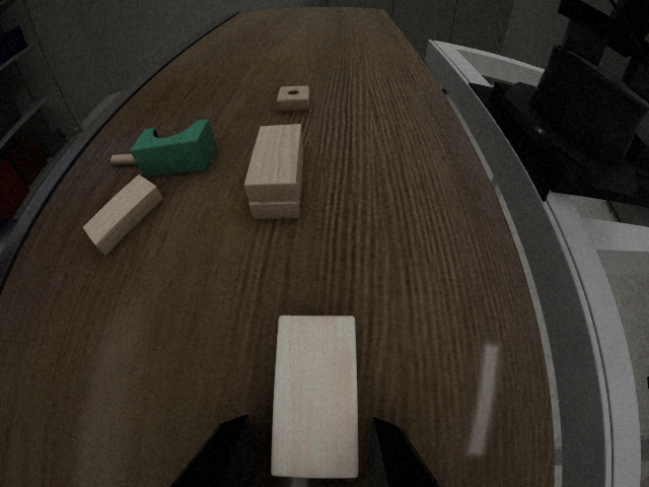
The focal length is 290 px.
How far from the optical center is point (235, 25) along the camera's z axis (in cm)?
49.2

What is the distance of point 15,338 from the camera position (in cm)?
11.5

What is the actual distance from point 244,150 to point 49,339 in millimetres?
197

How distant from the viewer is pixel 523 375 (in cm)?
11.1

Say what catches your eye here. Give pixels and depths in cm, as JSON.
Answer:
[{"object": "green arch block", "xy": [197, 156], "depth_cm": 18.3}, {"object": "natural rectangle block", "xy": [136, 193], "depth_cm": 16.7}, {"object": "square wooden block", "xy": [291, 101], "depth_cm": 23.1}]

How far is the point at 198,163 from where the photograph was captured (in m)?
0.189

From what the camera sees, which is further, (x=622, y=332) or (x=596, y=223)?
(x=596, y=223)

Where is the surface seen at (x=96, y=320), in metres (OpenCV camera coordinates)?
(-0.134, 0.045, 0.130)

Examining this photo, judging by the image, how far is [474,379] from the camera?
11.3 centimetres

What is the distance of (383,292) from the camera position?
141mm

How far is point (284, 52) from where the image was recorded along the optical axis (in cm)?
34.6

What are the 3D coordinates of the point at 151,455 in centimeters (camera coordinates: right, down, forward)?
(-8.0, 9.8, 9.2)

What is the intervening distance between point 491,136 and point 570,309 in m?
0.178

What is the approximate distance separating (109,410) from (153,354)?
0.139 ft

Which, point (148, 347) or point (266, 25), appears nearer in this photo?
point (148, 347)

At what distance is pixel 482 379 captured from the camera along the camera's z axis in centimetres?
11.3

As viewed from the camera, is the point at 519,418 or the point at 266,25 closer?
the point at 519,418

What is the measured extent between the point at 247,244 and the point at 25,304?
0.615 feet
